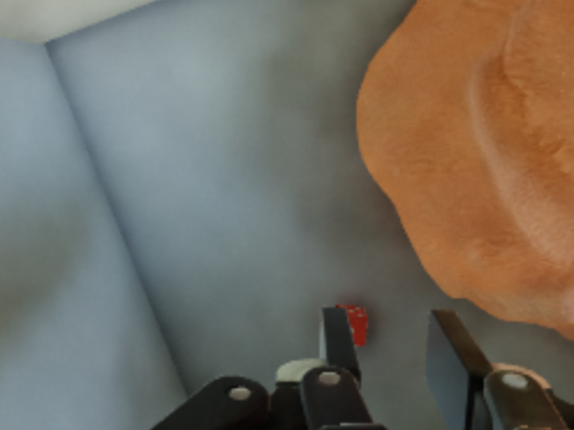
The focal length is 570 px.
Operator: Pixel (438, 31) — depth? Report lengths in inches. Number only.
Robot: 8.1
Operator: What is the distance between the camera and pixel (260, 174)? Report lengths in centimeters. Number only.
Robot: 27.3
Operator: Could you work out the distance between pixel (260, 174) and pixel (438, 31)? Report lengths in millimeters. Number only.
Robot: 108
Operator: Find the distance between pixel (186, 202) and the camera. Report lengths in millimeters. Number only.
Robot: 277
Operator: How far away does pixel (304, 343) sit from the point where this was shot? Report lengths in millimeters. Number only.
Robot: 292
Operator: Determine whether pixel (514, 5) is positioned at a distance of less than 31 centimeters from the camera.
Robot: yes
